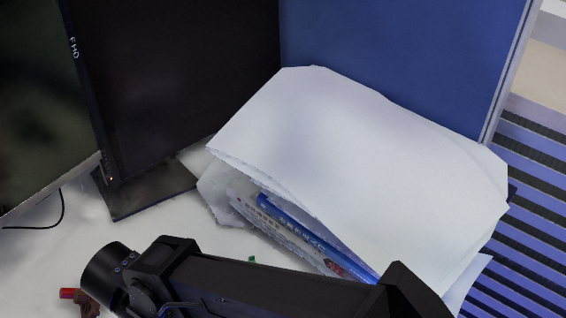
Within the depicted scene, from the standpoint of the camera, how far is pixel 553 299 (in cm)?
105.5

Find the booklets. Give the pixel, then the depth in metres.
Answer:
(325, 269), 0.874 metres

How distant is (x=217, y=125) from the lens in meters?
1.03

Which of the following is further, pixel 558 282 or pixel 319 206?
pixel 558 282

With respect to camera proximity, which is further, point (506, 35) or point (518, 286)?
point (518, 286)

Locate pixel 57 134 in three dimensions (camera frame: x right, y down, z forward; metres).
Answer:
(-0.281, -0.030, 0.776)

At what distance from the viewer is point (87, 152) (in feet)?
2.73

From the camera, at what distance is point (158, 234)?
3.059 feet

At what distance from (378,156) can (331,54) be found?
20.3cm

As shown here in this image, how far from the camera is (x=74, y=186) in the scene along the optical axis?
994mm

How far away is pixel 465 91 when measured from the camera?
875 millimetres

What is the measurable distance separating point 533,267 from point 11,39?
85.7cm

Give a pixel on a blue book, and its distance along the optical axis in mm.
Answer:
[349,267], 828 mm

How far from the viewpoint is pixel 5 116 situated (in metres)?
0.70

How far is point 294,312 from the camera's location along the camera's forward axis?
428mm

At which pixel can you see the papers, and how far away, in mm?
(352, 138), 907 mm

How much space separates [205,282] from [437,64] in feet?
1.73

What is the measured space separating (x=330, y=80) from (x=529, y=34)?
0.31m

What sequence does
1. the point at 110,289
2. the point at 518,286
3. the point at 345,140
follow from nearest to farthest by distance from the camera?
1. the point at 110,289
2. the point at 345,140
3. the point at 518,286

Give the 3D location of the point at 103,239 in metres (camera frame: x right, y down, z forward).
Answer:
(-0.266, 0.120, 0.922)
